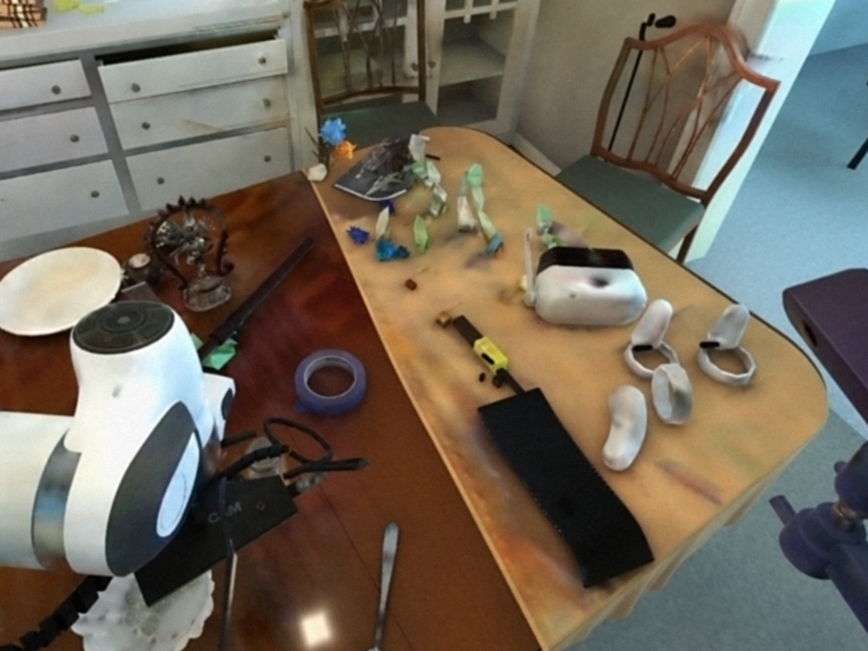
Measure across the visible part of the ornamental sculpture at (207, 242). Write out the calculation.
Actual span ~ 12.6 cm
Edge pixels: (170, 272), (228, 227)
Apparent span = sqrt((228 - 170)**2 + (272 - 227)**2) = 73 px
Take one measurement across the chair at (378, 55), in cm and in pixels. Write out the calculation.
Actual span ~ 44.5 cm
Edge pixels: (310, 64), (425, 49)
Apparent span = sqrt((425 - 310)**2 + (64 - 49)**2) = 116 px
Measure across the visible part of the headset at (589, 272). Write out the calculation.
Actual span ~ 18.3 cm
Edge pixels: (526, 270), (637, 275)
Apparent span = sqrt((637 - 526)**2 + (275 - 270)**2) = 111 px
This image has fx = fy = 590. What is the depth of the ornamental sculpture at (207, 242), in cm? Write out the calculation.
Distance = focal length * actual span / apparent span = 590 * 12.6 / 73 = 101.8 cm
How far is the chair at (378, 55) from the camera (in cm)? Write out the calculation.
Distance = focal length * actual span / apparent span = 590 * 44.5 / 116 = 226.3 cm
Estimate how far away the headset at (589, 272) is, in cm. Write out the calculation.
Distance = focal length * actual span / apparent span = 590 * 18.3 / 111 = 97.3 cm
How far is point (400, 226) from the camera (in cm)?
123.8
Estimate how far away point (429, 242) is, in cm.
118.8
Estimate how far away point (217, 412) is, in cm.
53.2
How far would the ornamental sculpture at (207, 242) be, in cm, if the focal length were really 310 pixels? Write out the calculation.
Distance = focal length * actual span / apparent span = 310 * 12.6 / 73 = 53.5 cm
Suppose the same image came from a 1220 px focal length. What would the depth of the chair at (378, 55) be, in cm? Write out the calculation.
Distance = focal length * actual span / apparent span = 1220 * 44.5 / 116 = 468.0 cm
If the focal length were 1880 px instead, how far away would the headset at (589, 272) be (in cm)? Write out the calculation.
Distance = focal length * actual span / apparent span = 1880 * 18.3 / 111 = 309.9 cm
